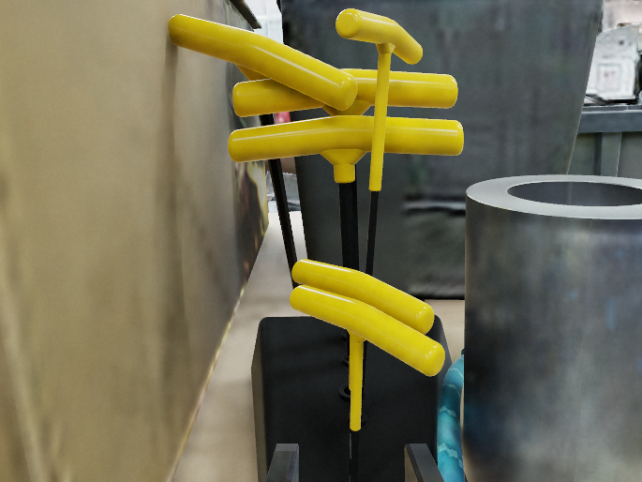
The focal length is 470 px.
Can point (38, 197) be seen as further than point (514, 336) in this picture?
No

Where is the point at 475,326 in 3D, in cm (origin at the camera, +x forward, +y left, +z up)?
(22.6, -7.4, -4.0)

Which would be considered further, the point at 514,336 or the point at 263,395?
the point at 263,395

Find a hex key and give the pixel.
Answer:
[417,345]

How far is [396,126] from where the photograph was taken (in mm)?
248

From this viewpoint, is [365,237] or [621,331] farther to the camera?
[365,237]

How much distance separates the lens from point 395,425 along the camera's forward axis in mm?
257

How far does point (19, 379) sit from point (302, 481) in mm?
141

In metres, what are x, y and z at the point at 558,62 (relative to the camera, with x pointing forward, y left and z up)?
(0.431, -0.227, 0.171)

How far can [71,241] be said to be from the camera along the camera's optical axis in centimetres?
16.8

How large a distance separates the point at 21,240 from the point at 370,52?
0.377 meters

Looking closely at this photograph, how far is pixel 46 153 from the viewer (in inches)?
6.02

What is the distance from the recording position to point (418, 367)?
0.517 feet

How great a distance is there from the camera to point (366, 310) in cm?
17.5

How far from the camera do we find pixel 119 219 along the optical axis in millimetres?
208

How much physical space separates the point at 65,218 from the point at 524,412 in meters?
0.198

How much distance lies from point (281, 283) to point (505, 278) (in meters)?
0.368

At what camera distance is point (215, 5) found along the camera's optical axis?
1.382 ft
